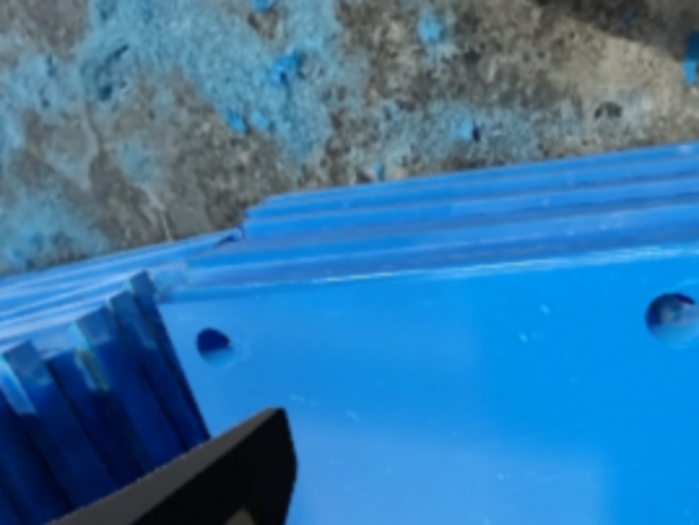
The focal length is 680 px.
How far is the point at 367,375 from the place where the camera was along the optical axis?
56.6 cm

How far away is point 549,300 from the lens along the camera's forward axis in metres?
0.460

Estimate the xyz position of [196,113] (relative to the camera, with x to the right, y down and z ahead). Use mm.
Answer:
(-148, -162, 823)

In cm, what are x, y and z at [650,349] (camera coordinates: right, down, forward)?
(20.9, 6.0, 43.3)

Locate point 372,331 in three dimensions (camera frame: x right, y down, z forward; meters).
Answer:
(0.026, 0.054, 0.547)

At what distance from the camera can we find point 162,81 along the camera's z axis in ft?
2.727

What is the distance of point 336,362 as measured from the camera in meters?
0.577

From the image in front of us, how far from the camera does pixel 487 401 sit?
51.7 cm

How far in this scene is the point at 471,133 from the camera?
65.8 centimetres

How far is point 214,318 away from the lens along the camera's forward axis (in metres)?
0.625

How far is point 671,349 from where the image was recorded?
0.425m

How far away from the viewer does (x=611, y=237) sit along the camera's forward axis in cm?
45.1
